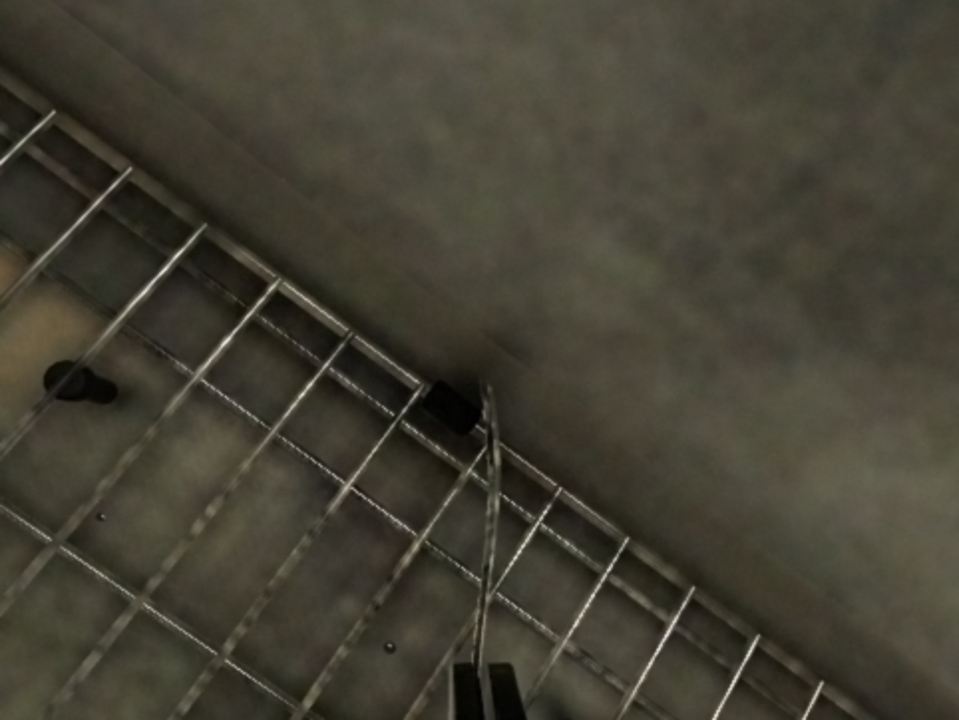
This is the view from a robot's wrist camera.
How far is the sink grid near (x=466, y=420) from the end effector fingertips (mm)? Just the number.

75

